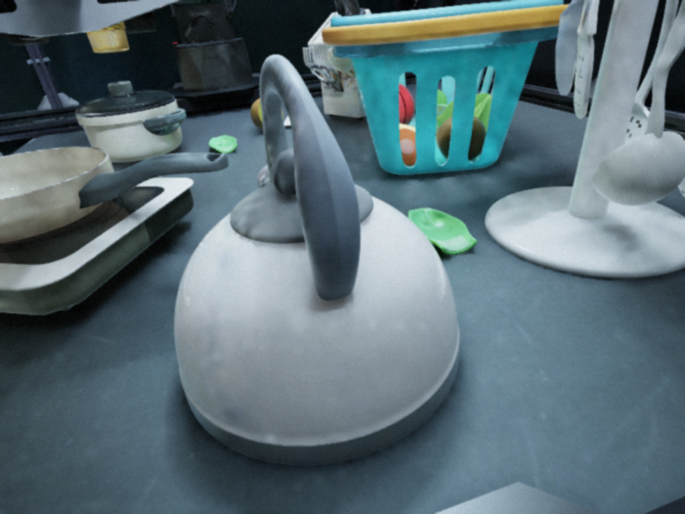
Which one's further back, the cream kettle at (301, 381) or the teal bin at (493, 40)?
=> teal bin
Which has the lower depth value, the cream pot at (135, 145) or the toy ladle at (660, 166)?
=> toy ladle
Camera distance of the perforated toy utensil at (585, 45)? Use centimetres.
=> 20.0
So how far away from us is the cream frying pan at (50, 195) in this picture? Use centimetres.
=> 24.1
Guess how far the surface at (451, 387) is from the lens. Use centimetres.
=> 17.3
